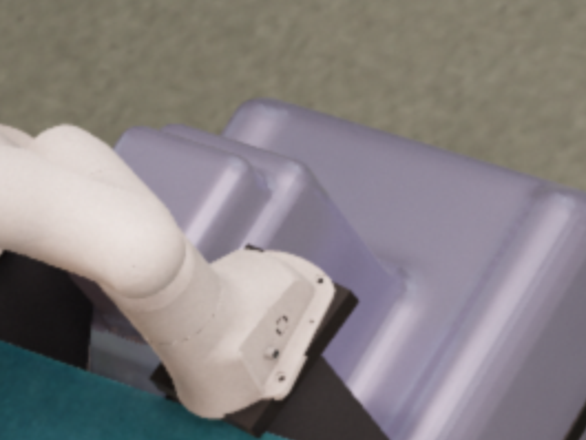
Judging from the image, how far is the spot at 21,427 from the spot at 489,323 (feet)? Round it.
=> Around 2 feet, point to point.
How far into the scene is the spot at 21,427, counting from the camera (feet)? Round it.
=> Looks like 15 feet.
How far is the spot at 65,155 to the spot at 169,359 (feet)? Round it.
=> The distance is about 1 foot.
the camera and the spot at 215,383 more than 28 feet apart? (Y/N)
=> N
